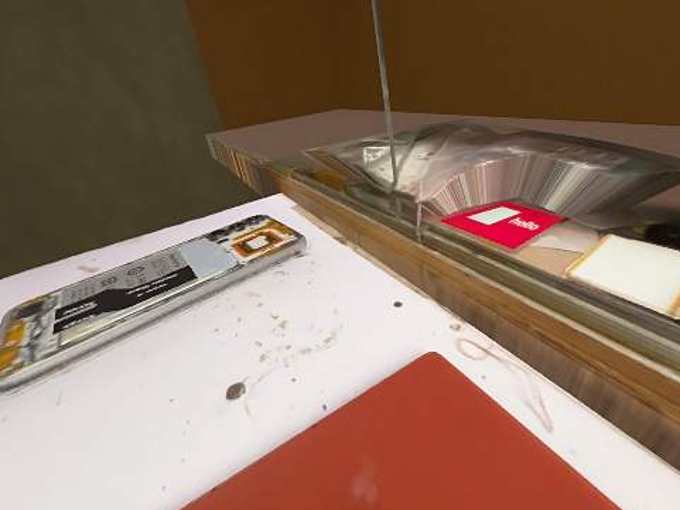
Quick one: depth of the surface at (397, 496)?
Options: 44 mm | 88 mm | 173 mm

88 mm

Depth to the surface at (433, 417), please.
Options: 207 mm | 104 mm

104 mm

Out of the opened silver phone at (81, 325) and the surface at (304, 481), which is closer in?
Options: the opened silver phone at (81, 325) | the surface at (304, 481)

the surface at (304, 481)

Camera-to-surface at (30, 373) range?
Options: 142 mm | 88 mm

142 mm

In this picture, how far from the camera is the surface at (443, 454)?
Options: 371 mm | 94 mm | 149 mm | 235 mm

94 mm

